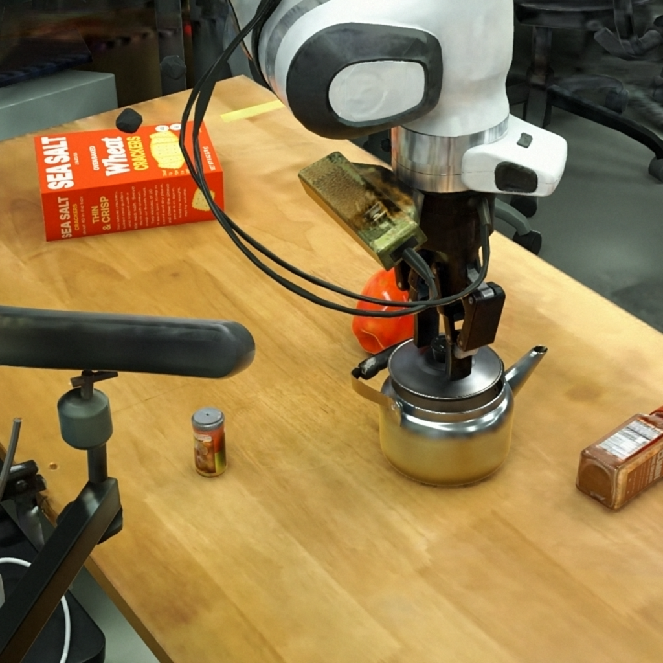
What depth does the camera see the small can at (x=204, y=427) at?
=> 115.1 centimetres
What is the depth value of the point at (x=230, y=446)?
=> 121.7 centimetres
What distance separates the point at (x=360, y=332) from the camera?
=> 130.9 centimetres
Find out if the point at (x=140, y=445) is farther than 60 centimetres from the camera
True or false?
=> true
Let me know the depth of the point at (x=384, y=587).
=> 106.8 centimetres
Could you estimate how far the point at (x=594, y=476) is from the camera?
=> 113.9 centimetres
